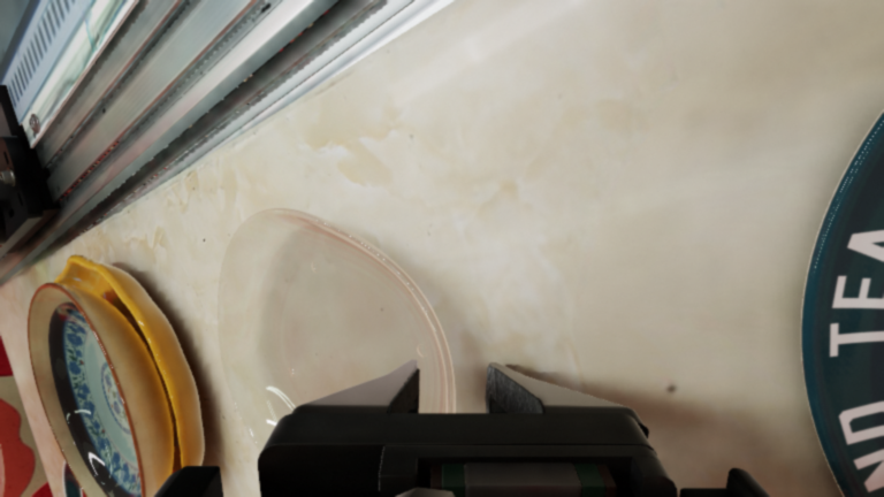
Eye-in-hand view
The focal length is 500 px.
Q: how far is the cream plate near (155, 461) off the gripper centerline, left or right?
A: The left/right displacement of the cream plate near (155, 461) relative to the tool tip is 17.1 centimeters left.
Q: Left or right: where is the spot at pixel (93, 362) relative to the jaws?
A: The lateral correction needed for the spot at pixel (93, 362) is to the left.
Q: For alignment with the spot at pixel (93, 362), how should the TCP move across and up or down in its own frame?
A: To line the gripper up with the spot at pixel (93, 362) in its own frame, it should move 25.8 centimeters left and 8.2 centimeters down.
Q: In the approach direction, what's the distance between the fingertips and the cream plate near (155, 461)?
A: Along the gripper's pointing direction, the cream plate near (155, 461) lies ahead of the fingertips by 9.3 centimeters.
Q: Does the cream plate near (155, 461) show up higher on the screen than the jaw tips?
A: No.
